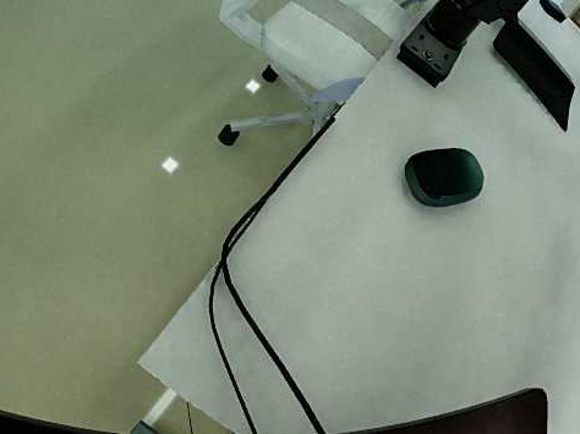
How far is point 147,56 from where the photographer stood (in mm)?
1181

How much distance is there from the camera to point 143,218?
98.3cm

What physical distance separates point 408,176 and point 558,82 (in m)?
0.523

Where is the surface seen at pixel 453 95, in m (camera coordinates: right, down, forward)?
(0.216, -0.155, 0.425)

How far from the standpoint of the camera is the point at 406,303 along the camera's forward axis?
30.1 cm

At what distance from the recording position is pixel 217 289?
0.262m

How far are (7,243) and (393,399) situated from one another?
1.063 m

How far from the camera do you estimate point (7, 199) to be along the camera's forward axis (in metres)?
0.869

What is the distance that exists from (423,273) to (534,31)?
73.0 cm

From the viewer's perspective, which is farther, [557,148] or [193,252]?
[193,252]

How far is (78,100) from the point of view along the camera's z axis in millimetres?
1045

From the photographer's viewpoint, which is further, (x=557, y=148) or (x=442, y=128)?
(x=557, y=148)

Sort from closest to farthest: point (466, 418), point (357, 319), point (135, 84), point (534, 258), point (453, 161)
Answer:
point (466, 418) → point (357, 319) → point (453, 161) → point (534, 258) → point (135, 84)

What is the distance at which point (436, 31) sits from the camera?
412mm

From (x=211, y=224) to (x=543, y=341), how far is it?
2.899 ft

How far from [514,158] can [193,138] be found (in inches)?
37.06

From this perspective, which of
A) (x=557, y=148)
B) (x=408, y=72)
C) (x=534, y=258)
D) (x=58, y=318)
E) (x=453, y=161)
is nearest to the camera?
(x=453, y=161)

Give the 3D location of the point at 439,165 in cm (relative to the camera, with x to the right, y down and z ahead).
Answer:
(14.5, -4.8, 32.8)

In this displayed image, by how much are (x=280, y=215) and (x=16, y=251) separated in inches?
37.23

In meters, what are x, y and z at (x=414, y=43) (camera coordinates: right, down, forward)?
(0.157, -0.212, 0.397)

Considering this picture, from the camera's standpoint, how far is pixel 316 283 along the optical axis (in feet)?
0.937

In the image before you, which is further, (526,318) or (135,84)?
(135,84)

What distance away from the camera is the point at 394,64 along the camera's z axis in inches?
16.25
